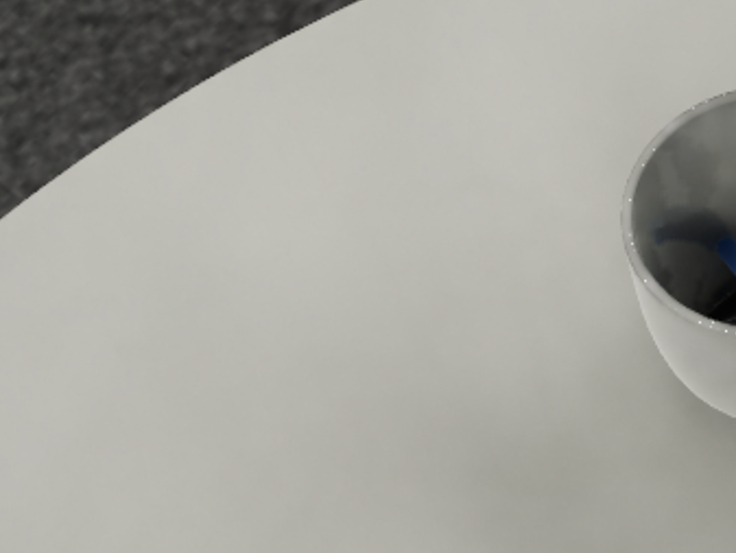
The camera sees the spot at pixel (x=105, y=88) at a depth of one hundred seventy-six centimetres.
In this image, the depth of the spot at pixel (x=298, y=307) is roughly seventy-four centimetres.
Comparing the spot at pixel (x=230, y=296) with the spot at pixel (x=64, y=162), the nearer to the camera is the spot at pixel (x=230, y=296).
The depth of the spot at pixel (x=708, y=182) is sixty-six centimetres.
